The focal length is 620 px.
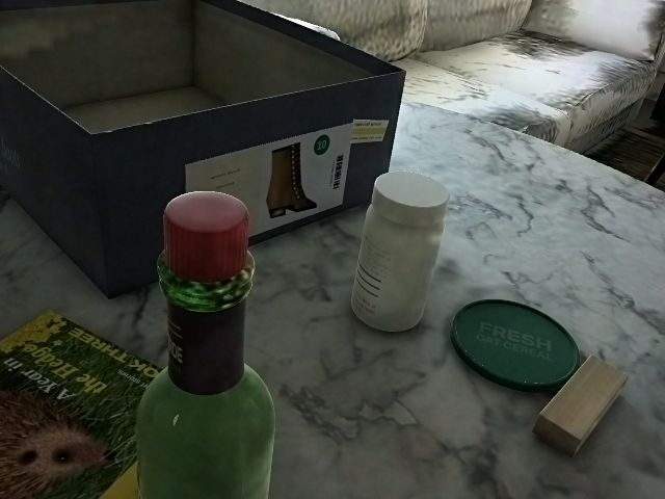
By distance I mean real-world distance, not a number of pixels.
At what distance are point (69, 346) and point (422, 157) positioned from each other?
1.361ft

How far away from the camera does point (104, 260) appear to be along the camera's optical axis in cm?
39.1

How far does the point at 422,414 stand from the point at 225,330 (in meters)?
0.205

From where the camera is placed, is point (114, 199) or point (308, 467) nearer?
point (308, 467)

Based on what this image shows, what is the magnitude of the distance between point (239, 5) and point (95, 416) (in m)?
0.467

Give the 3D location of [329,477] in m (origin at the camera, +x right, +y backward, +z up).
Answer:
(-0.001, -0.316, -0.115)

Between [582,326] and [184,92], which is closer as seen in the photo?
[582,326]

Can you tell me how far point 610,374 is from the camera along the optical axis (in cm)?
38.3

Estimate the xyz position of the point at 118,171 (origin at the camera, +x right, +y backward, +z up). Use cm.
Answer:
(-12.5, -36.6, 4.6)

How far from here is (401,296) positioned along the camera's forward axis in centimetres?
39.6

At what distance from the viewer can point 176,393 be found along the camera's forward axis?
0.660ft

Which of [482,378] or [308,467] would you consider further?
[482,378]

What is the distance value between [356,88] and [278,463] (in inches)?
11.18

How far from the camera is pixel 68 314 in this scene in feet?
1.288

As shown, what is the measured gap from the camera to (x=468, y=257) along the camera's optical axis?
504 mm

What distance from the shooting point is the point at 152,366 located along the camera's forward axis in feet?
1.156

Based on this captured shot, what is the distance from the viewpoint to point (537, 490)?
0.325 m
